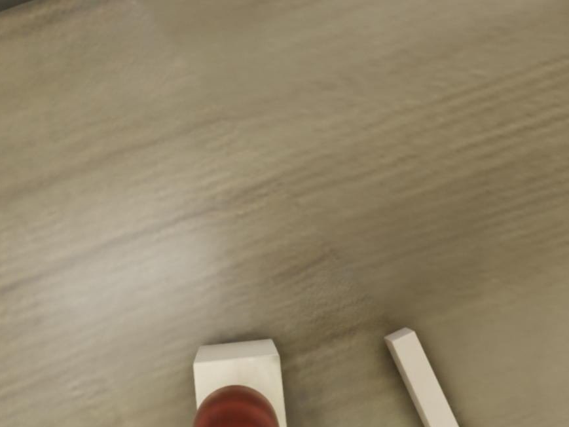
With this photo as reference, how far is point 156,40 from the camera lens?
0.648 ft

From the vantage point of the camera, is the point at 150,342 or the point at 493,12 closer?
the point at 150,342

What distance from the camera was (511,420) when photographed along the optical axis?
7.93 inches

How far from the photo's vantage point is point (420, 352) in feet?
0.622

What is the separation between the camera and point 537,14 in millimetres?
215

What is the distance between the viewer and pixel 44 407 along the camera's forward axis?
0.183 meters

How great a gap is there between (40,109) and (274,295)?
11.9cm

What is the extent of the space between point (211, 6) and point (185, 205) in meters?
0.083

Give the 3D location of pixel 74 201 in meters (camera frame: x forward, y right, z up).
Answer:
(0.190, -0.083, 0.005)

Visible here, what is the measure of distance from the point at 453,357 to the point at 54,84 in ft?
0.630

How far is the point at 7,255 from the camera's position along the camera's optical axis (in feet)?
0.608

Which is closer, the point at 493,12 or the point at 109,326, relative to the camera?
the point at 109,326

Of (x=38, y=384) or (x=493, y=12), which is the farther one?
(x=493, y=12)

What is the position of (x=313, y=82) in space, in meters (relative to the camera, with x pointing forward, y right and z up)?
(0.203, 0.011, 0.053)

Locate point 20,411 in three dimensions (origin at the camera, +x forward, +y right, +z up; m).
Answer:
(0.182, -0.101, -0.076)

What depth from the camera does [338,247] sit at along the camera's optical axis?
0.654 feet

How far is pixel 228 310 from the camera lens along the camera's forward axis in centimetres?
19.3

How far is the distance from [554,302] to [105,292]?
177 millimetres

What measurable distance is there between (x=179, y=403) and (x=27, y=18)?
0.545 ft

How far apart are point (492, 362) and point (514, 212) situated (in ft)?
0.196

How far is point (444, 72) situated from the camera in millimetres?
209
